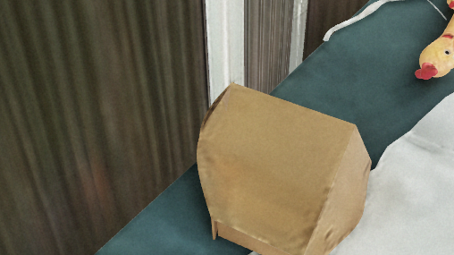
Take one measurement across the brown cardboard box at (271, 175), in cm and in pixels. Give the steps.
Actual size ≈ 15.2 cm
Edges: (196, 152), (364, 204)
Apparent size = √((364 - 196)² + (204 - 152)²) = 176 px
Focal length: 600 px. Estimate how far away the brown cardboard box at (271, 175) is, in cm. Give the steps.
Depth = focal length · actual size / apparent size = 600 · 15.2 / 176 = 51.8 cm
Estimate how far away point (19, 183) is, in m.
0.717
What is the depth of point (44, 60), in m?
0.682
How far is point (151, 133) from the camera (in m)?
0.927
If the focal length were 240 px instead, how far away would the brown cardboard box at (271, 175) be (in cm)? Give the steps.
Depth = focal length · actual size / apparent size = 240 · 15.2 / 176 = 20.7 cm
